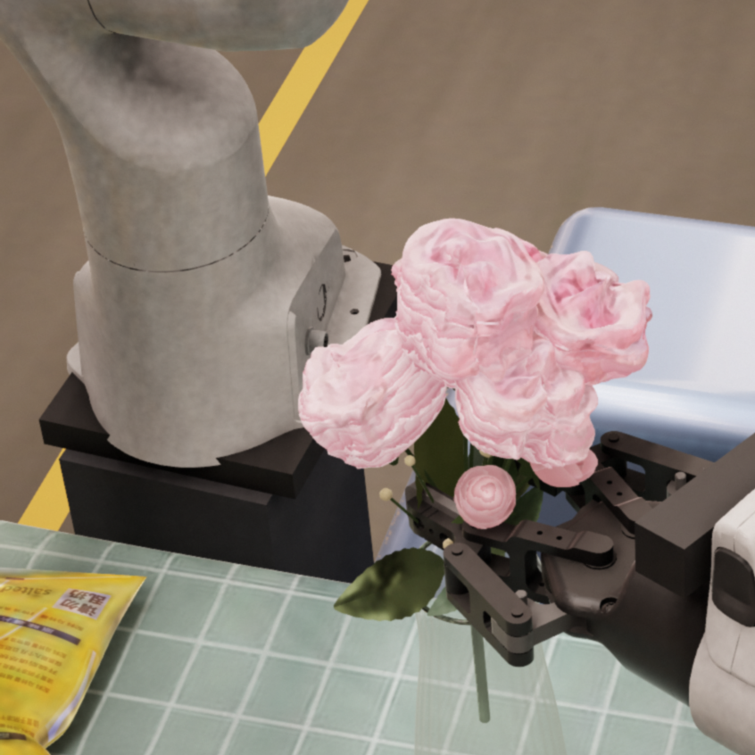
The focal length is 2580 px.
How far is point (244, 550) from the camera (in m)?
1.59
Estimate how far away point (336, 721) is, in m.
1.42
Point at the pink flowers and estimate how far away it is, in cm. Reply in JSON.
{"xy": [555, 327], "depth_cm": 107.0}
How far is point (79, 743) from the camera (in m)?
1.42
